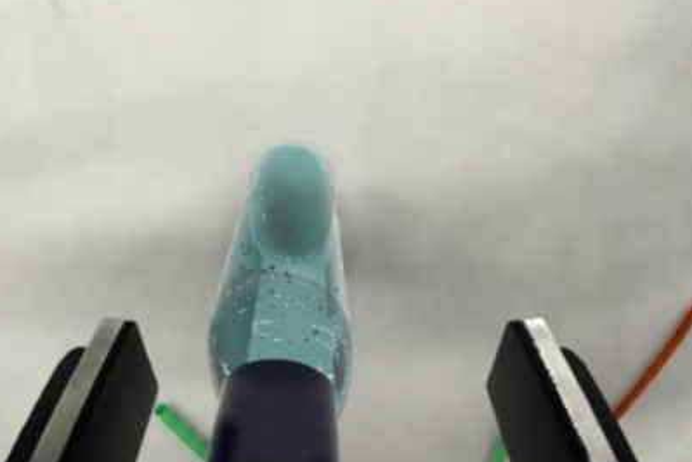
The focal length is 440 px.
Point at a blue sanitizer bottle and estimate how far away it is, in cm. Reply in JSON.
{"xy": [300, 323], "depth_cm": 7.9}
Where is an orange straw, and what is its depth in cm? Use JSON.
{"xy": [652, 369], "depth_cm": 21.0}
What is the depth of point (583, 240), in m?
0.17
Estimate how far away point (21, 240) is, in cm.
17.2
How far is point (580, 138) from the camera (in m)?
0.15
